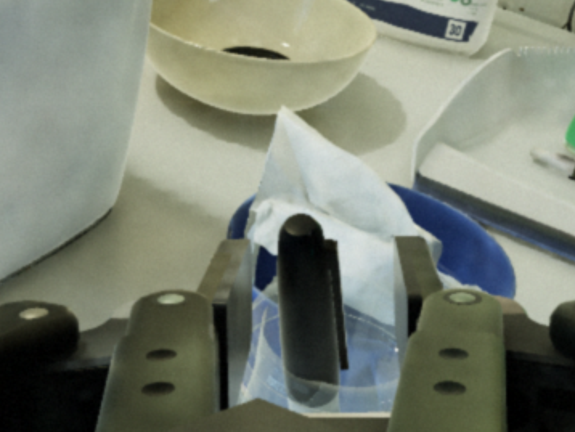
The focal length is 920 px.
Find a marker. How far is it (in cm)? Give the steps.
Location: (322, 339)
Edge pixels: (278, 303), (341, 297)
Size in the image = sqrt((341 - 278)**2 + (303 - 297)**2) = 63 px
Actual size ~ 1.3 cm
Distance from the camera = focal length * actual size / size in the image = 920 * 1.3 / 63 = 19.0 cm
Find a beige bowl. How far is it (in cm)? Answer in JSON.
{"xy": [228, 81], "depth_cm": 48.1}
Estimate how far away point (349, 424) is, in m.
0.103
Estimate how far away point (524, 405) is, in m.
0.129
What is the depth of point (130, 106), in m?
0.382
